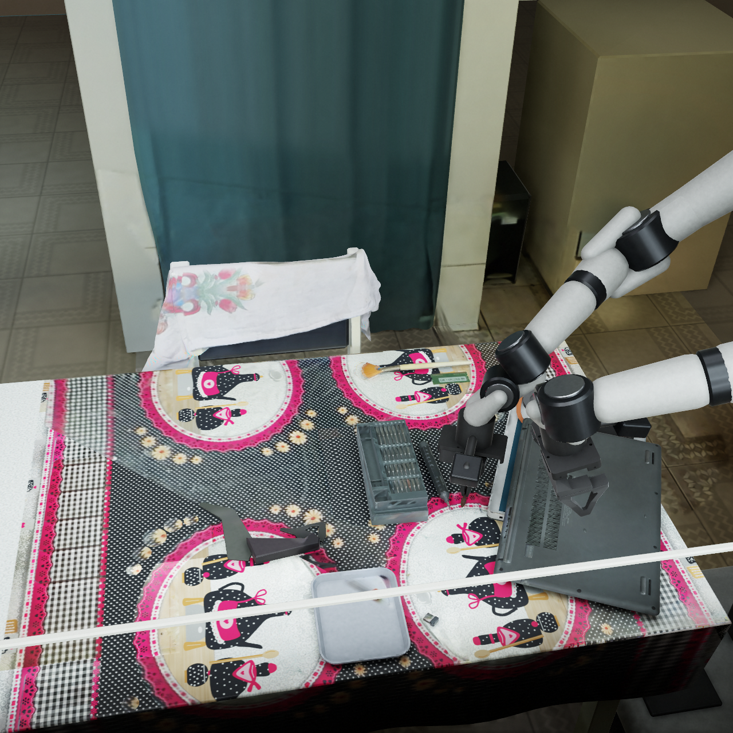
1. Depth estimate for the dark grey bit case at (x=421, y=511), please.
1.37 m
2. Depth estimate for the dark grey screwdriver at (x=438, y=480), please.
1.44 m
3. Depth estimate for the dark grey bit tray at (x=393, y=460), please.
1.43 m
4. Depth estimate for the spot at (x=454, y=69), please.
2.49 m
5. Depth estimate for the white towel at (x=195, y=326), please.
1.75 m
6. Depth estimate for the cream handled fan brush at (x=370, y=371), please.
1.67 m
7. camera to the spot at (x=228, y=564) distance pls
1.32 m
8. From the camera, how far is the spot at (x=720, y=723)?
1.72 m
